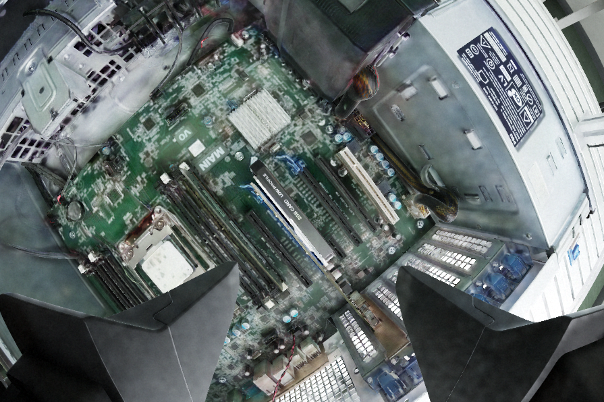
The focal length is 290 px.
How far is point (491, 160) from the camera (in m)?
0.145
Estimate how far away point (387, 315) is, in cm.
21.5
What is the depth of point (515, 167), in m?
0.128
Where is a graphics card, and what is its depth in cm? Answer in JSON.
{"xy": [317, 243], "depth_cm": 19.8}
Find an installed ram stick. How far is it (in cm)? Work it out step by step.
Location: (197, 184)
Edge pixels: (182, 167), (282, 287)
Apparent size = sqrt((282 - 182)^2 + (287 - 167)^2) = 156 px
Physical size: about 13.4 cm
Depth = focal length * physical size / apparent size = 290 * 13.4 / 156 = 24.9 cm
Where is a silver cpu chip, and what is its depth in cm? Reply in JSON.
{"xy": [173, 268], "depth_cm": 25.2}
